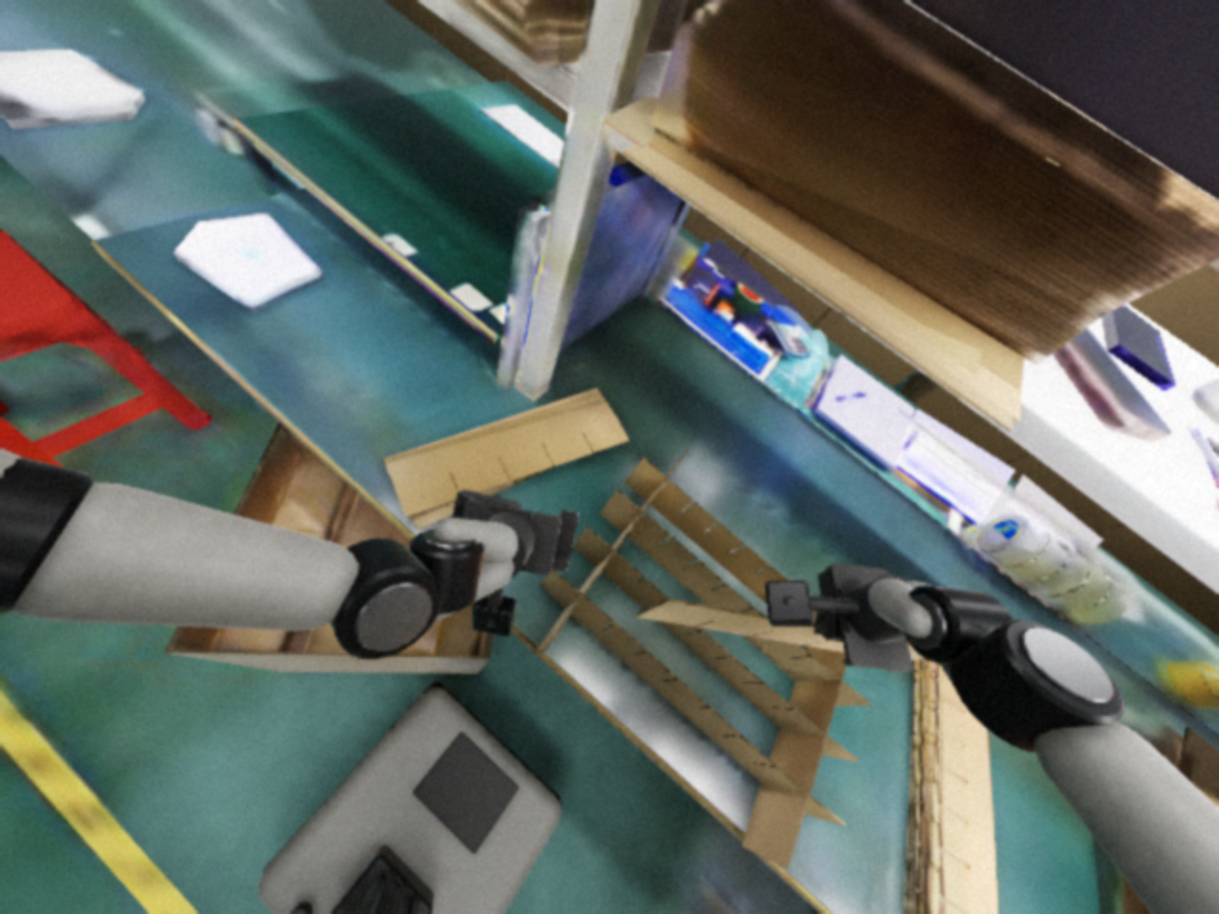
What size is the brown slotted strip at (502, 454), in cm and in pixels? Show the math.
True size ≈ 42.2 cm
Edges: (396, 490), (616, 417)
Size in pixels = sqrt((616 - 396)^2 + (490 - 417)^2) = 232 px
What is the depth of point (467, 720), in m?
1.091
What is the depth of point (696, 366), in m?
1.054
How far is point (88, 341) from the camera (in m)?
1.046
